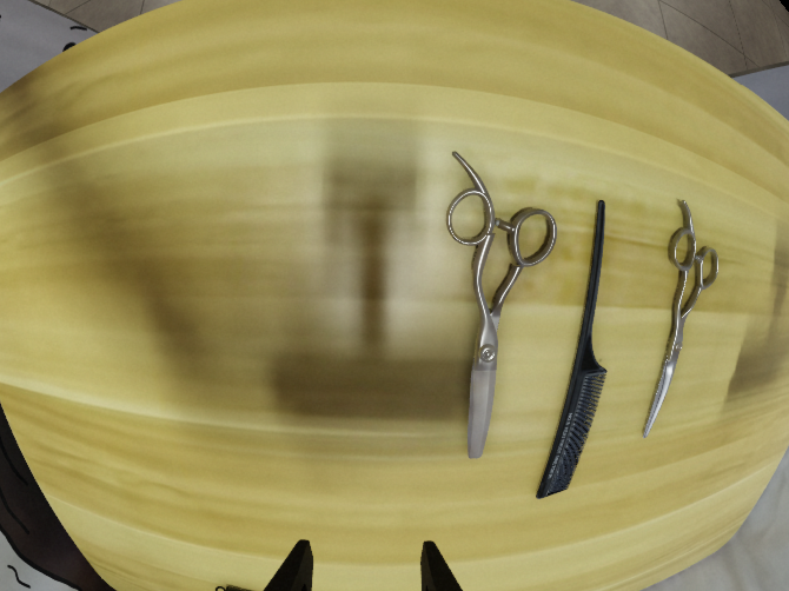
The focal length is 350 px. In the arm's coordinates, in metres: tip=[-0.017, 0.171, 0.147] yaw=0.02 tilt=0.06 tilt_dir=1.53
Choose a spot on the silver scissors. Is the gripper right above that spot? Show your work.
Silver scissors: pixel (484, 369)
Where the gripper would land: (370, 409)
Offset right in the image: about 0.060 m
Offset up in the image: about 0.027 m
Image right, in the arm's axes = (cos(yaw), sin(yaw)) = (cos(0.02), sin(0.02)) = (1.000, 0.020)
Image up, in the arm's axes = (-sin(yaw), cos(yaw)) = (-0.020, 1.000)
Move = offset right * image right + offset up * image up = 0.060 * (1.000, 0.020) + 0.027 * (-0.020, 1.000) = (0.059, 0.028) m
Target = tip + move = (-0.017, 0.171) + (0.059, 0.028) = (0.042, 0.199) m
Length of the move = sqrt(0.059^2 + 0.028^2) = 0.065 m
Lined up (within 0.02 m)? 0.065 >= 0.02, so no
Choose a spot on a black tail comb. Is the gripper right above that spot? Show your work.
Black tail comb: pixel (584, 372)
Where the gripper would land: (370, 409)
Offset right in the image: about 0.124 m
Offset up in the image: about 0.021 m
Image right, in the arm's axes = (cos(yaw), sin(yaw)) = (cos(0.02), sin(0.02)) = (1.000, 0.020)
Image up, in the arm's axes = (-sin(yaw), cos(yaw)) = (-0.020, 1.000)
Move = offset right * image right + offset up * image up = 0.124 * (1.000, 0.020) + 0.021 * (-0.020, 1.000) = (0.124, 0.023) m
Target = tip + move = (-0.017, 0.171) + (0.124, 0.023) = (0.107, 0.194) m
Length of the move = sqrt(0.124^2 + 0.023^2) = 0.126 m
Lined up (within 0.02 m)? 0.126 >= 0.02, so no
